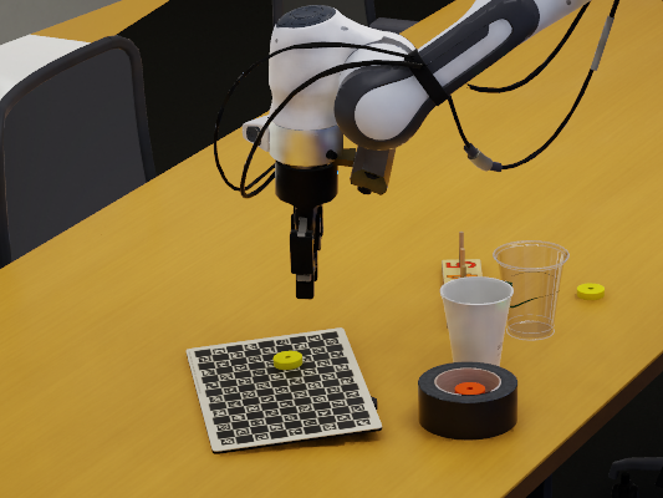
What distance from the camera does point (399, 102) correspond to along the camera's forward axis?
3.313 meters

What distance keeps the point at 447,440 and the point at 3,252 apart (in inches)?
35.18

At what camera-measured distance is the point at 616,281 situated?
3846 millimetres

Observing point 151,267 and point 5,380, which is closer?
point 5,380

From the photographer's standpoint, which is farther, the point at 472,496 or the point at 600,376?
the point at 600,376

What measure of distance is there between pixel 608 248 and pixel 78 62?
85.2 centimetres

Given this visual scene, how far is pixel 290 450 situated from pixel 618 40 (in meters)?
1.625

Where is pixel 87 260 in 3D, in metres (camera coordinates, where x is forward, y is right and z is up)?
(3.951, -0.329, -0.016)

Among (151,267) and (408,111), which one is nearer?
(408,111)

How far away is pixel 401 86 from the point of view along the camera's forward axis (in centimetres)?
331.1

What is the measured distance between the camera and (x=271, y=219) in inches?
160.71

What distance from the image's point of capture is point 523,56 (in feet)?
15.573

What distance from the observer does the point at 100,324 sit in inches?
147.48

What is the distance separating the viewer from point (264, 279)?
12.720ft

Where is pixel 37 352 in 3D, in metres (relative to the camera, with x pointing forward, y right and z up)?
(3.664, -0.368, -0.130)

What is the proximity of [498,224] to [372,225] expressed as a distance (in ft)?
0.570

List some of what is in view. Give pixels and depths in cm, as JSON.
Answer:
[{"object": "clear plastic cup", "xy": [542, 274], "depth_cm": 362.6}, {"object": "dark tape roll", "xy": [474, 417], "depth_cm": 339.1}, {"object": "white cup", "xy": [470, 314], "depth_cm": 351.6}]

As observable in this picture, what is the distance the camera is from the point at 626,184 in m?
4.185
